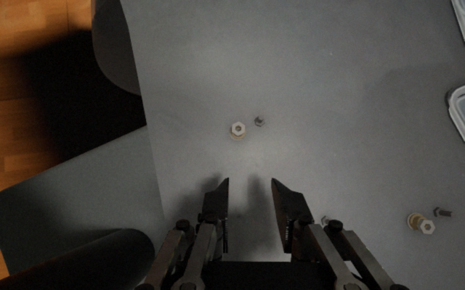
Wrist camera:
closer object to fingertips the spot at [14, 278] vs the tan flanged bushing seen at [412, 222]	the tan flanged bushing seen at [412, 222]
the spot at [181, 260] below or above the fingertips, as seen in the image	below
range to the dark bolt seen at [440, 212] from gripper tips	0.18 m
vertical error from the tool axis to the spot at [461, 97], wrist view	up 0.04 m
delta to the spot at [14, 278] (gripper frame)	left 0.27 m, down 0.18 m, forward 0.10 m
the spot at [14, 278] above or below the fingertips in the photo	below
